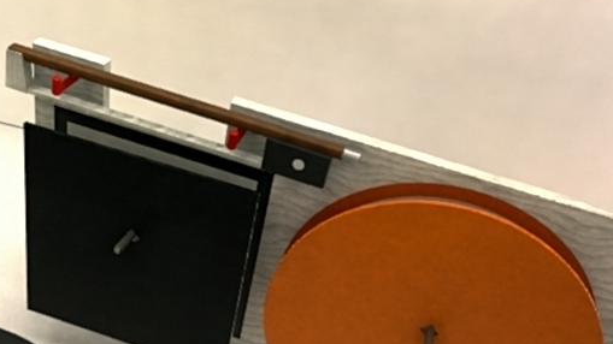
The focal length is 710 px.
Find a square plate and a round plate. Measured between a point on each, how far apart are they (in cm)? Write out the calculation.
Square plate: at (189, 285), depth ≈ 42.2 cm
Round plate: at (329, 309), depth ≈ 40.8 cm
Difference across the image ≈ 8.3 cm
Depth difference = 42.2 - 40.8 = 1.4 cm
Distance = √(difference across the image² + depth difference²) = √(8.3² + 1.4²) = 8.4 cm
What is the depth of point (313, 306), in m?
0.410
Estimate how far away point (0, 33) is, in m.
0.642
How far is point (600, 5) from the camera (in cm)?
54.4
